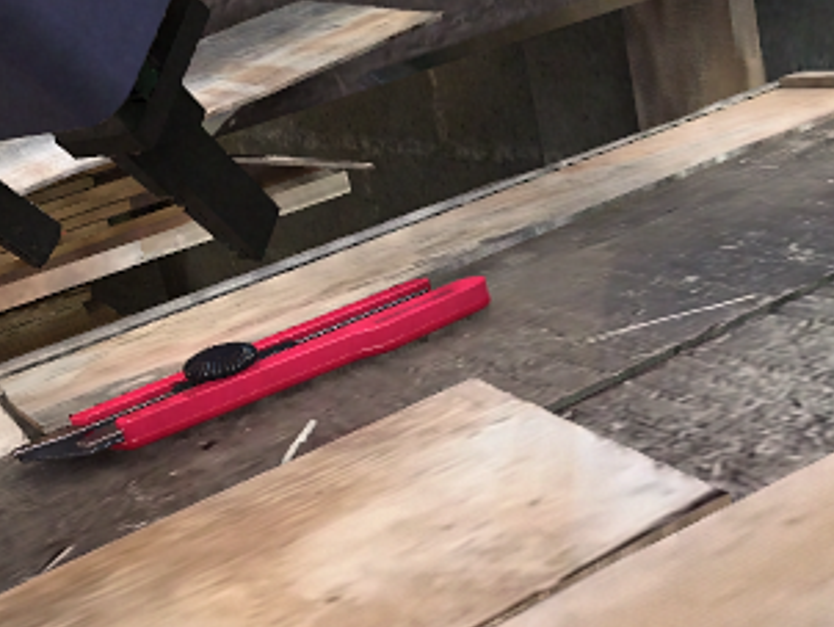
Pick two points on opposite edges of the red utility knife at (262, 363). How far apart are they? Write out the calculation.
True size ≈ 15.9 cm
Edge pixels: (18, 458), (485, 277)
Size in pixels = √((485 − 18)² + (458 − 277)²) = 501 px
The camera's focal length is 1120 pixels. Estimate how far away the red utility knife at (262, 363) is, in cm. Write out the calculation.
Distance = focal length × true size / size in pixels = 1120 × 15.9 / 501 = 35.5 cm
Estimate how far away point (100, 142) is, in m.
0.235
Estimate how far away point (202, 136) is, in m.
0.271
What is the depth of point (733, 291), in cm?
33.4
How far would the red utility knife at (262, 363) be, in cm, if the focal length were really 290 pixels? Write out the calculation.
Distance = focal length × true size / size in pixels = 290 × 15.9 / 501 = 9.2 cm
